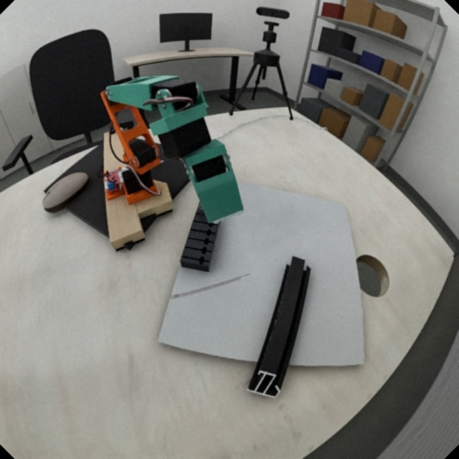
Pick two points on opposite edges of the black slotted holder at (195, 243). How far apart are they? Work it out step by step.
Actual size ≈ 3.9 cm
Edges: (187, 236), (215, 243)
Size in pixels = √((215 - 187)² + (243 - 236)²) = 29 px
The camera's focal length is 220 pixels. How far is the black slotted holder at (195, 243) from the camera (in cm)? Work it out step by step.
Distance = focal length × actual size / size in pixels = 220 × 3.9 / 29 = 29.6 cm
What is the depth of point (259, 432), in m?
0.170
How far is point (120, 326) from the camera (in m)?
0.236
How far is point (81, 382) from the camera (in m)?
0.180
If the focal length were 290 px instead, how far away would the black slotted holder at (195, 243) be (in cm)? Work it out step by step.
Distance = focal length × actual size / size in pixels = 290 × 3.9 / 29 = 39.0 cm
